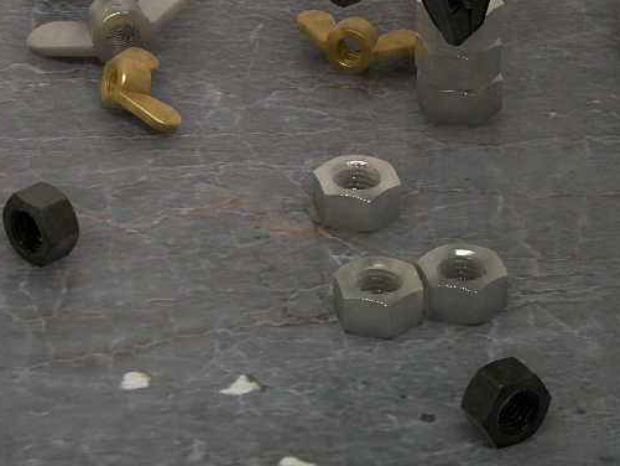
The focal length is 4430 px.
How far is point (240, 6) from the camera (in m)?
1.434
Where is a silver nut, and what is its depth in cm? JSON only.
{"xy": [374, 193], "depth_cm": 130.7}
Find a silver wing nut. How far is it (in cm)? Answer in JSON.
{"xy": [50, 39], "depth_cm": 140.5}
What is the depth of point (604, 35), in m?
1.415
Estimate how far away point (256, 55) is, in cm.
140.6
